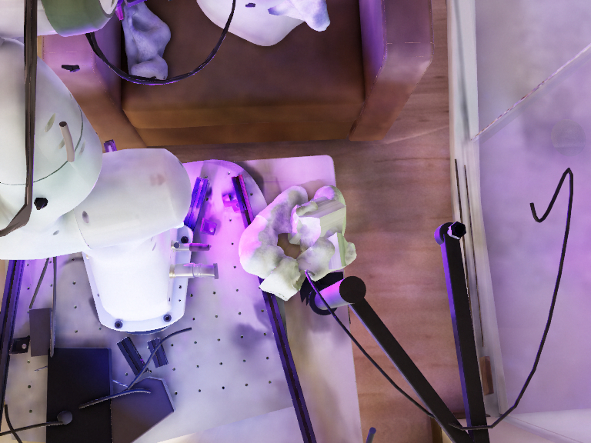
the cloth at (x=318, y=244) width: 20.0 cm
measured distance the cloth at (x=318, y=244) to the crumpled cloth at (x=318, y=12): 43.3 cm
